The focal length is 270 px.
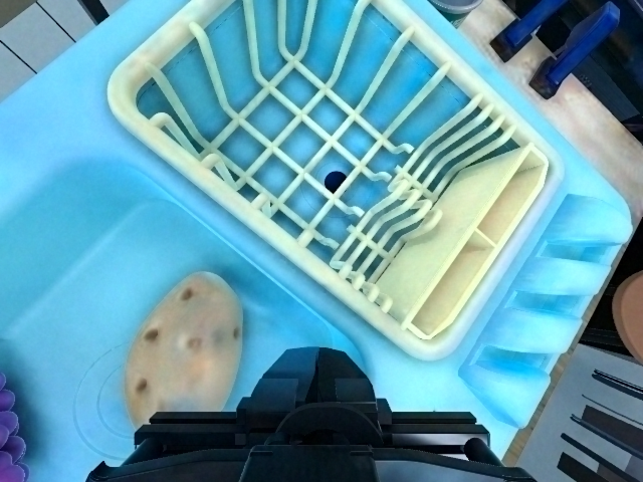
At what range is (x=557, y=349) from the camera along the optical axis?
11.6 cm

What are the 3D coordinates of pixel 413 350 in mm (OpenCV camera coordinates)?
(39, 47, 115)

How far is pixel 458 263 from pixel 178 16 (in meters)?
0.165

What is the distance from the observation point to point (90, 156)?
4.23 inches

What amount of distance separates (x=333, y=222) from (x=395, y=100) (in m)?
0.084

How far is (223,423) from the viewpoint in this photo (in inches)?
3.27

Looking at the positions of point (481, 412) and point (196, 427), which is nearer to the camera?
point (196, 427)

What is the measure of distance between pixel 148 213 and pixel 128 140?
63 mm

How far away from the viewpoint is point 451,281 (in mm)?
133

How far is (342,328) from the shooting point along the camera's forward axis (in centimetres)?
12.0

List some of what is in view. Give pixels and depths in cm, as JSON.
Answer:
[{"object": "yellow dish rack", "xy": [454, 231], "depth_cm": 13.2}, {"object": "potato", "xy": [192, 319], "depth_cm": 12.8}, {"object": "blue clamp", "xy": [545, 87], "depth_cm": 24.5}]

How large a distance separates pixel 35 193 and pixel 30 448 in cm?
13.8

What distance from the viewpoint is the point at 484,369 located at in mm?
119

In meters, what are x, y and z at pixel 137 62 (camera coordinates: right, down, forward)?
(-0.071, -0.069, 0.104)

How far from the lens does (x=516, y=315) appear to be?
123 millimetres

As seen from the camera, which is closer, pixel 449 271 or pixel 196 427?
pixel 196 427

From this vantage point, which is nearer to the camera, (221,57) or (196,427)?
(196,427)

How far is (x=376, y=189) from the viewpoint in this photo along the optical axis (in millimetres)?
183
